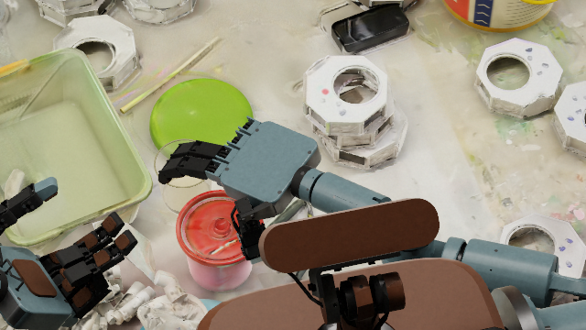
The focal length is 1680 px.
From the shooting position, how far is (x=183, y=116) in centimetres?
240.9

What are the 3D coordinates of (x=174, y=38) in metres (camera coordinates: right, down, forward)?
(-0.178, -0.189, 2.516)

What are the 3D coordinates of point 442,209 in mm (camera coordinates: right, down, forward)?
(209, 62, 2343)

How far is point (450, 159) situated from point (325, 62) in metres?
0.226

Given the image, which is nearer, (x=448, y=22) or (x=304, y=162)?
(x=304, y=162)

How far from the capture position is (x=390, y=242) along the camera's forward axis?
1.451 m

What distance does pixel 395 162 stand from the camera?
2.388 m

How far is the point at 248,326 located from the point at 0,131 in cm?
94.5

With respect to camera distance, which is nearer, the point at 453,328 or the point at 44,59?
the point at 453,328

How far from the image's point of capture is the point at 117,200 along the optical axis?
92.46 inches

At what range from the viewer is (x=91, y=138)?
7.902 feet

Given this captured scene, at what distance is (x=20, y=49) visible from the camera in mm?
2505

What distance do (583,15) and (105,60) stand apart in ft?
2.372

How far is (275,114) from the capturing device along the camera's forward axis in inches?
95.94

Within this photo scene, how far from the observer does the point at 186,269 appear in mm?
2287

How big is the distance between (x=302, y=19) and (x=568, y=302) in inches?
23.85

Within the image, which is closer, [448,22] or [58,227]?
[58,227]
